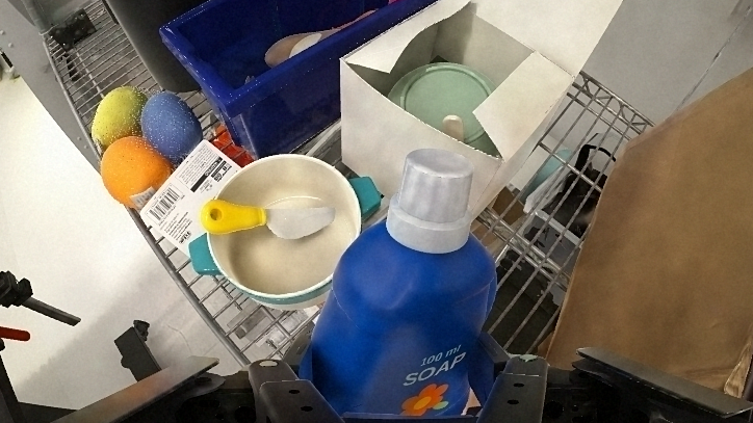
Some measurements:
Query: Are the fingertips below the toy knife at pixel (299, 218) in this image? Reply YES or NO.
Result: YES.
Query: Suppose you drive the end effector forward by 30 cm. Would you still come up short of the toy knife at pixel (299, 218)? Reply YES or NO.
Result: NO
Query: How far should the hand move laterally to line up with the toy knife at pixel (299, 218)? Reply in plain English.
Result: Close to 7.3 cm left.
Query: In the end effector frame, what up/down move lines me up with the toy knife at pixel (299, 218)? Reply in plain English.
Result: Estimate: 5.5 cm up.
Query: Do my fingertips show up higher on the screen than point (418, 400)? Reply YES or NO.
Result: YES.
